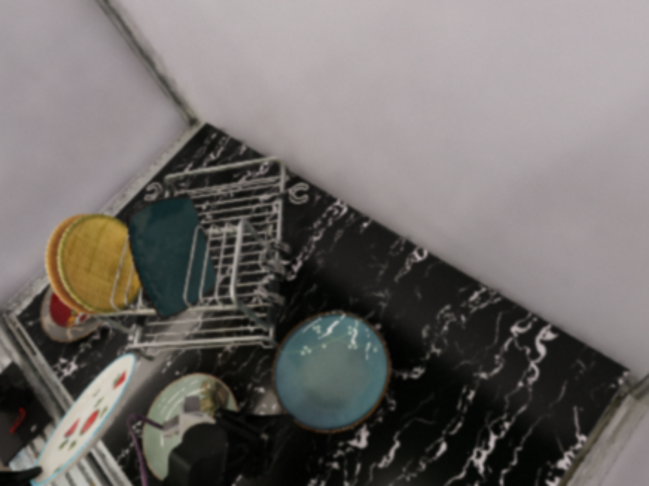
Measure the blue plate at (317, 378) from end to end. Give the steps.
Actual size ≈ 21.1 cm
Opposite edges: (331, 312), (331, 432)
Apparent size = 432 - 312 = 120 px
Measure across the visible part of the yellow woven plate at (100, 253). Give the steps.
Actual size ≈ 16.8 cm
Opposite edges: (85, 307), (96, 214)
Apparent size = √((96 - 85)² + (307 - 214)²) = 94 px
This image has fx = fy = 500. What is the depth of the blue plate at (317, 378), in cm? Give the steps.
Depth = focal length × actual size / apparent size = 500 × 21.1 / 120 = 87.9 cm
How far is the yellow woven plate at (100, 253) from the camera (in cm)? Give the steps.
Depth = focal length × actual size / apparent size = 500 × 16.8 / 94 = 89.4 cm
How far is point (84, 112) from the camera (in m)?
1.219
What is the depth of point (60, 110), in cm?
117.6
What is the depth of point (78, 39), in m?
1.127
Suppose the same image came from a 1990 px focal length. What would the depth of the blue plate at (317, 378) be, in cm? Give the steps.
Depth = focal length × actual size / apparent size = 1990 × 21.1 / 120 = 349.9 cm
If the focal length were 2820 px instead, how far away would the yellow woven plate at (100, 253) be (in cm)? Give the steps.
Depth = focal length × actual size / apparent size = 2820 × 16.8 / 94 = 504.0 cm
